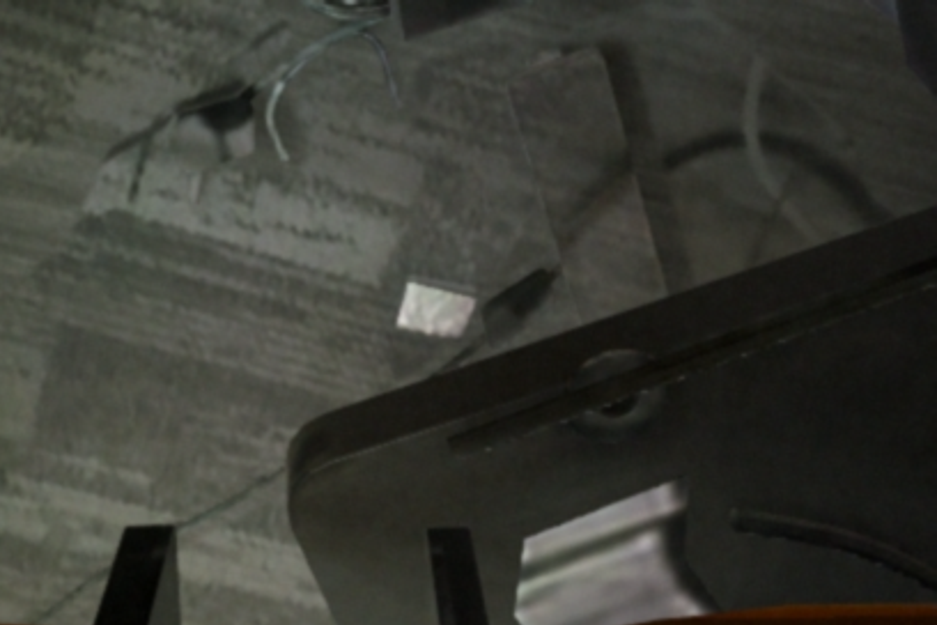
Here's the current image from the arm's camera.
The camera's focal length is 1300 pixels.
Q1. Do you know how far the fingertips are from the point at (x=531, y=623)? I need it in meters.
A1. My estimate: 0.124 meters.

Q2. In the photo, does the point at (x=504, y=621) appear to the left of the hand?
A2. No.

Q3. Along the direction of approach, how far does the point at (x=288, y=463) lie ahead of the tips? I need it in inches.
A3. Roughly 3.9 inches.

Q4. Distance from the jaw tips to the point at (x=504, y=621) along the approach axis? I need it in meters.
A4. 0.090 meters more.

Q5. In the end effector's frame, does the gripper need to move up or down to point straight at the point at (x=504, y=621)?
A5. You'd move down.

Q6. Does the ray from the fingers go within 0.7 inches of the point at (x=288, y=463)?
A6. No.

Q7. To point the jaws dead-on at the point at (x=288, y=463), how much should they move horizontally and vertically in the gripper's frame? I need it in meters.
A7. Shift 0.007 meters to the left and 0.030 meters down.

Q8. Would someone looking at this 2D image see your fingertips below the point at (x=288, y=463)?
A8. Yes.

